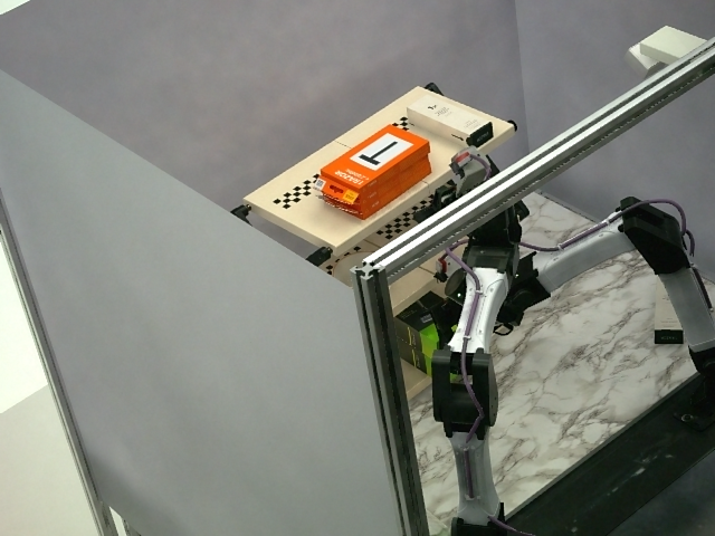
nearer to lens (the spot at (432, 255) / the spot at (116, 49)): the spot at (432, 255)
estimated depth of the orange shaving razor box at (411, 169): 3.0 metres
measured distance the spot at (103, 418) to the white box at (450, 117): 0.8 metres
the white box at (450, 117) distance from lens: 3.1 metres
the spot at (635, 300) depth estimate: 3.3 metres
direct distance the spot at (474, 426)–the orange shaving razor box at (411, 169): 0.6 metres
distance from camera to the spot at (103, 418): 3.0 metres
